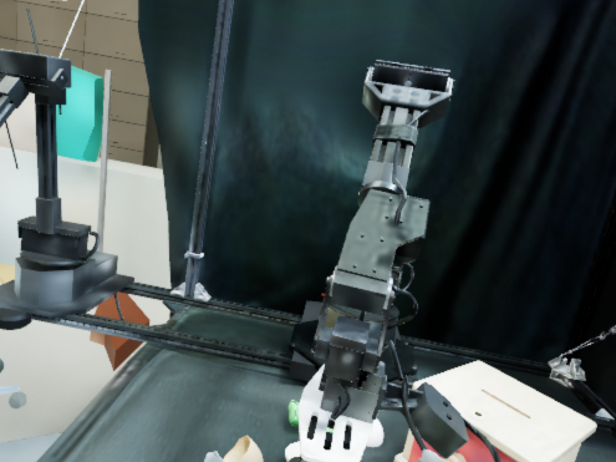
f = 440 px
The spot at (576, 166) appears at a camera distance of 79 centimetres.
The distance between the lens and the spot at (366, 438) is 36 centimetres.
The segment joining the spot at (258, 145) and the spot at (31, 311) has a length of 46 centimetres.
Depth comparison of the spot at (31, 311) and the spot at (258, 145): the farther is the spot at (258, 145).
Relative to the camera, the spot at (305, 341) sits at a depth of 72 centimetres.
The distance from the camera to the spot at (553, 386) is 82 centimetres.
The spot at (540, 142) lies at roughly 78 centimetres from the camera.
